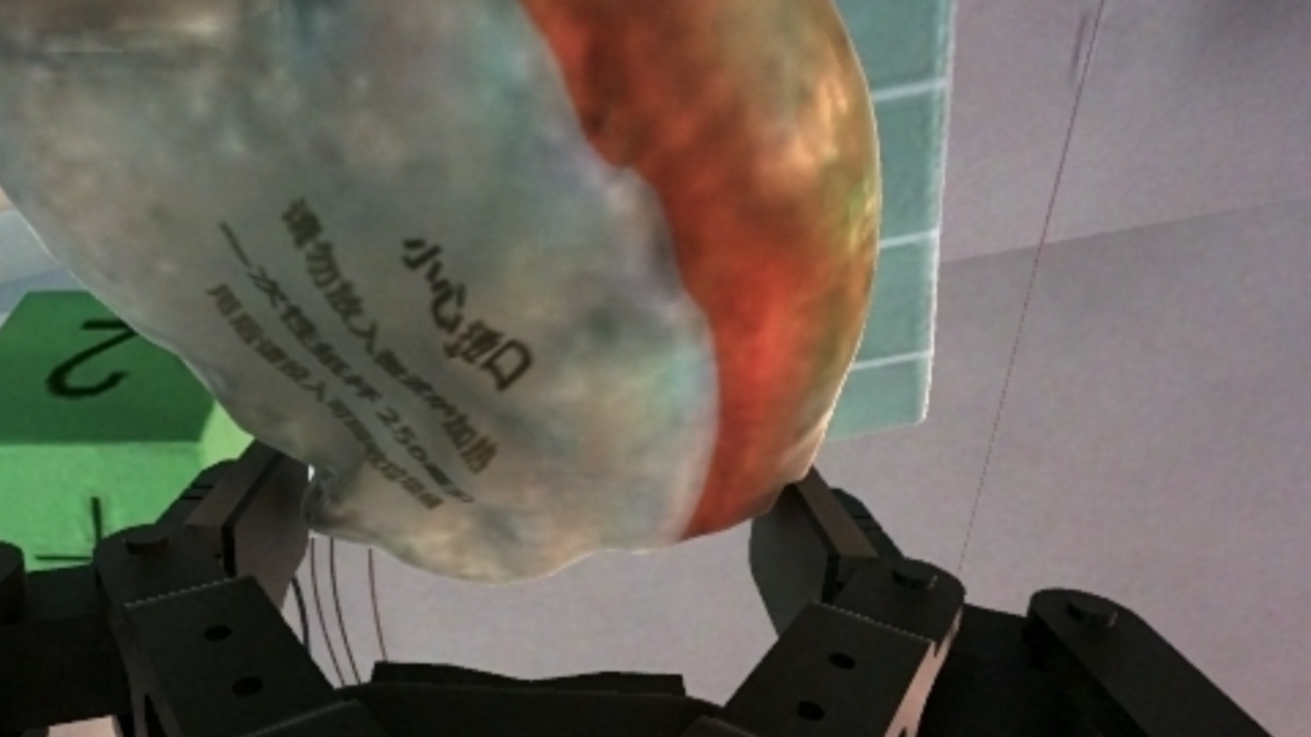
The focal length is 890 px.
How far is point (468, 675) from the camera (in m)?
0.089
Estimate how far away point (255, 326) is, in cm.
10.9
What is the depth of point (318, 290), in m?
0.104
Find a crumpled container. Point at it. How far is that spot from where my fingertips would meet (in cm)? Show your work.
Where the fingertips would meet: at (532, 491), depth ≈ 15.5 cm
Crumpled container: at (345, 214), depth ≈ 9.9 cm
Forward = object depth - fingertip depth = 9.9 - 15.5 = -5.6 cm
Right of the fingertips ≈ -2.0 cm
Down from the fingertips ≈ -3.7 cm
Straight-line distance = sqrt(forward^2 + right^2 + down^2) = sqrt((-5.6)^2 + (-2.0)^2 + (-3.7)^2) = 7.0 cm
